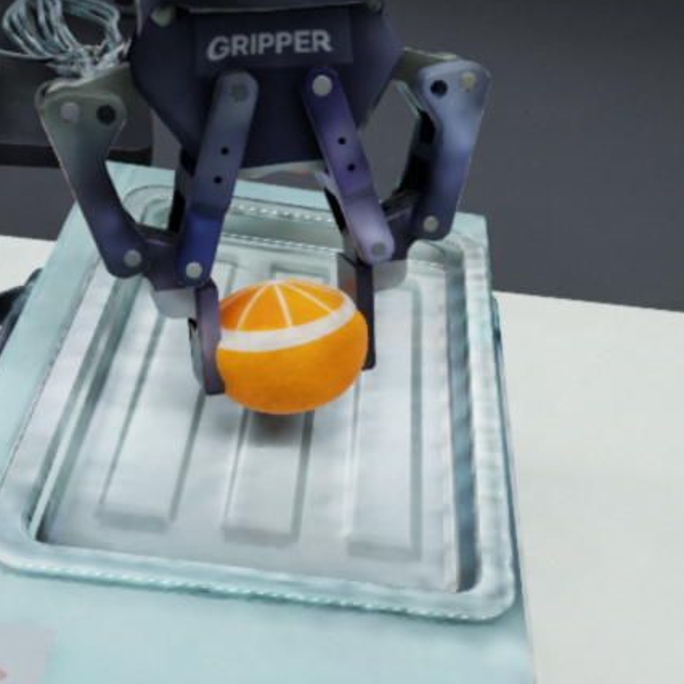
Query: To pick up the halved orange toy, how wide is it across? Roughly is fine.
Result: 2in
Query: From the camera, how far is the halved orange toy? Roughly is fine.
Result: 15in
